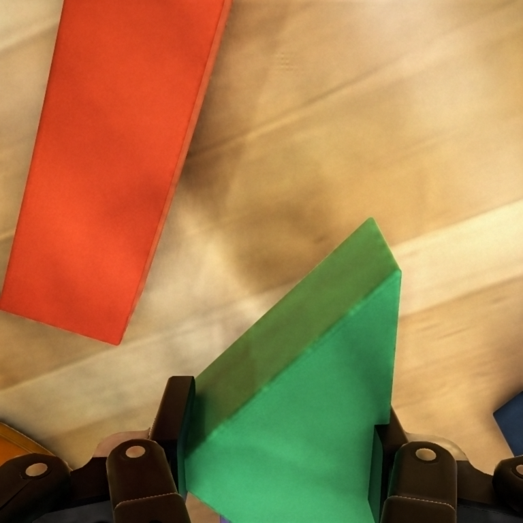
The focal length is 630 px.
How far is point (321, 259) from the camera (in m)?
0.215
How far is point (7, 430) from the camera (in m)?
0.240
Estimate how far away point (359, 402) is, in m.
0.142
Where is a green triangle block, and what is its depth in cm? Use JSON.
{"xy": [314, 426], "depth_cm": 14.4}
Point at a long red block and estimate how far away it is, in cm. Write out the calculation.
Position in the image: (88, 226)
Opposite edges: (37, 132), (180, 174)
Apparent size = √((180 - 37)² + (174 - 132)²) = 149 px
Physical size ≈ 3.8 cm
Distance = focal length · physical size / apparent size = 630 · 3.8 / 149 = 16.1 cm
